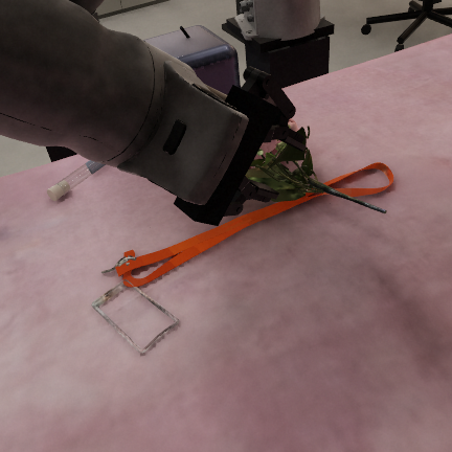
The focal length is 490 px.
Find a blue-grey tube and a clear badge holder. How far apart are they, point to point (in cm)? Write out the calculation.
Blue-grey tube: pixel (69, 182), depth ≈ 72.0 cm
Clear badge holder: pixel (145, 322), depth ≈ 51.3 cm
Gap in the image plane ≈ 21.0 cm
Depth gap = 72.0 - 51.3 = 20.7 cm
Distance = √(gap in the image plane² + depth gap²) = √(21.0² + 20.7²) = 29.5 cm
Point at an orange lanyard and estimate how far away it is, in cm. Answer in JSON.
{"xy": [238, 223], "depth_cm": 61.1}
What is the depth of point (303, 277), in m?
0.530
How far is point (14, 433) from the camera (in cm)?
44.0
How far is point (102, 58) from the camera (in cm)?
27.6
